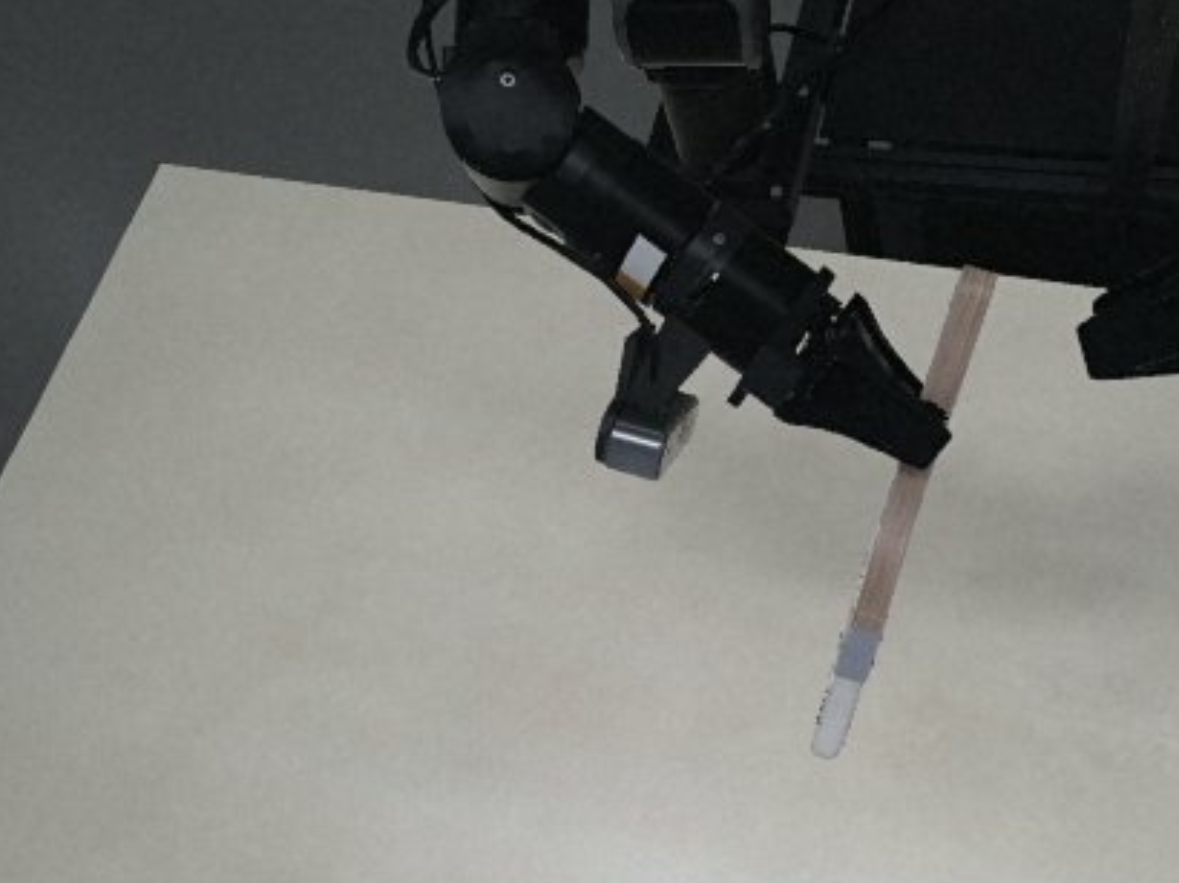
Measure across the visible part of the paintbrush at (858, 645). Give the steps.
True size ≈ 14.3 cm
Edge pixels: (822, 759), (915, 469)
Apparent size = √((915 − 822)² + (759 − 469)²) = 305 px
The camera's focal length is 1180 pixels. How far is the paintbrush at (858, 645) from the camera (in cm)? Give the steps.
Depth = focal length × true size ÷ apparent size = 1180 × 14.3 ÷ 305 = 55.3 cm
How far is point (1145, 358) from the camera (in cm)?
42.9
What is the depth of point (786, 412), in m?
0.516
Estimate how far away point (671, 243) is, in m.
0.503
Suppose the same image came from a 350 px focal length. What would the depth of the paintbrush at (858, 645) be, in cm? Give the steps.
Depth = focal length × true size ÷ apparent size = 350 × 14.3 ÷ 305 = 16.4 cm
